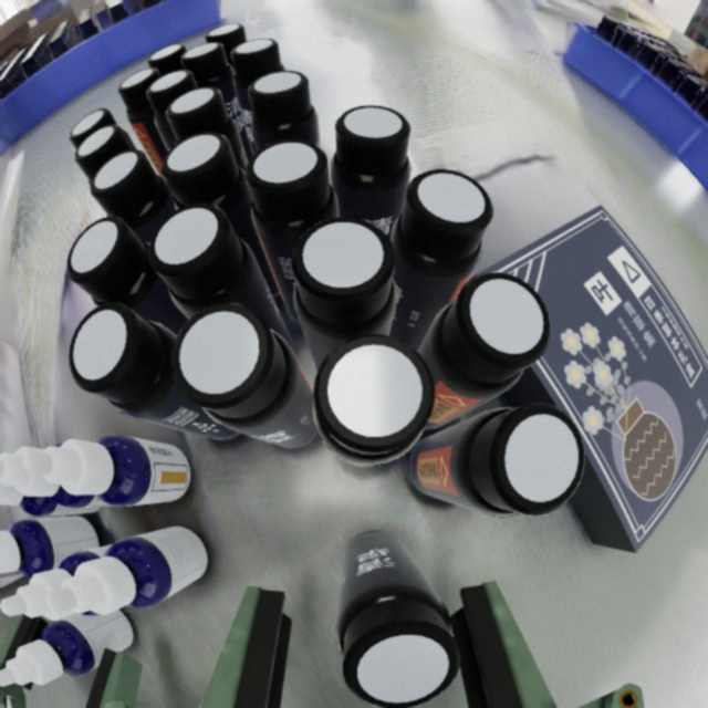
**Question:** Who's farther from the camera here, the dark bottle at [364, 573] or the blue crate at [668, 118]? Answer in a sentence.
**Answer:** Looking at the dark bottle at [364, 573] and the blue crate at [668, 118], the one further back is the blue crate.

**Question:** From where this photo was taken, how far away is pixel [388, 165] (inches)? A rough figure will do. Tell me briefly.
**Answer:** The scene depth at pixel [388, 165] is 4 inches.

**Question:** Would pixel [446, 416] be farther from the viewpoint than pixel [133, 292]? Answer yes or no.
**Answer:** Yes.

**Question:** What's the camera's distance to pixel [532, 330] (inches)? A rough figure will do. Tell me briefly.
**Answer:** The camera sees pixel [532, 330] at a depth of 3 inches.

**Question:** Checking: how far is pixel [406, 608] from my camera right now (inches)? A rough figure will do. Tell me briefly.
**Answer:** The depth of pixel [406, 608] is 3 inches.

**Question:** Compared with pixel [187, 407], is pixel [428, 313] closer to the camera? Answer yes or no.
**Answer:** No.

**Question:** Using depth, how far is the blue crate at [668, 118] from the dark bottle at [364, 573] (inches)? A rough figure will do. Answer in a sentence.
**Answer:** The blue crate at [668, 118] and the dark bottle at [364, 573] are 24 inches apart.

